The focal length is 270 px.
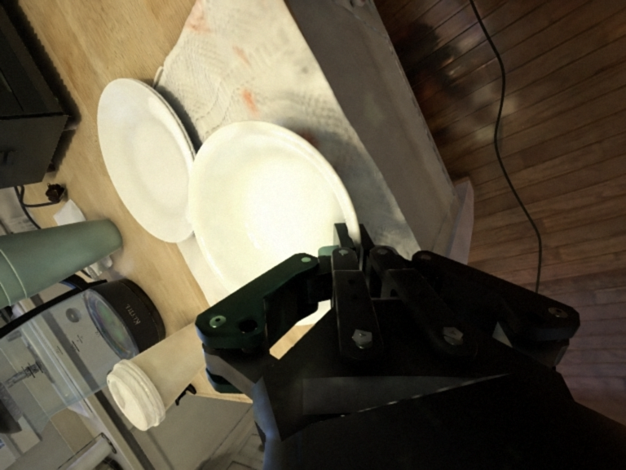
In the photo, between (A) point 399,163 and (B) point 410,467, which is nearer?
(B) point 410,467

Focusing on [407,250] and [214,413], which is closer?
[407,250]

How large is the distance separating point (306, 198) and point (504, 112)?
94.2 cm

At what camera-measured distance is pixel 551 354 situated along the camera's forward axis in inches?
3.38

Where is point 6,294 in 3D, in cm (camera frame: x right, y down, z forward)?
(-37.0, 7.1, 32.9)

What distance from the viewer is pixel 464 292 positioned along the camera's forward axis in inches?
4.35

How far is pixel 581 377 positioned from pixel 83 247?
60.17 inches

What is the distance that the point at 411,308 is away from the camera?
3.46 inches

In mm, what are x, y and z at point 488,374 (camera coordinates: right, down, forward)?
(45, 36, 70)

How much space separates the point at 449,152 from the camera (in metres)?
0.947

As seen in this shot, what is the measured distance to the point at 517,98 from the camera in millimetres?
808

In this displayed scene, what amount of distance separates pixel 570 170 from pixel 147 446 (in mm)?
2093

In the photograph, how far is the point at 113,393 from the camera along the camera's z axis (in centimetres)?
34.3

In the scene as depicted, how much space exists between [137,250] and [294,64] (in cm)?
39.0

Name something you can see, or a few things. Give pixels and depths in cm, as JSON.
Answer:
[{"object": "white lidded cup", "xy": [182, 361], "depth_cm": 35.2}, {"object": "white plate", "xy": [147, 183], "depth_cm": 33.4}, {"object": "stacked green cups", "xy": [61, 260], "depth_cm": 37.2}, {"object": "white lid", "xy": [134, 403], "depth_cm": 31.5}]

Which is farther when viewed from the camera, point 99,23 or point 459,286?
point 99,23

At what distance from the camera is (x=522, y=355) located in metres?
0.080

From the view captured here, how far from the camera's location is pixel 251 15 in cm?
19.4
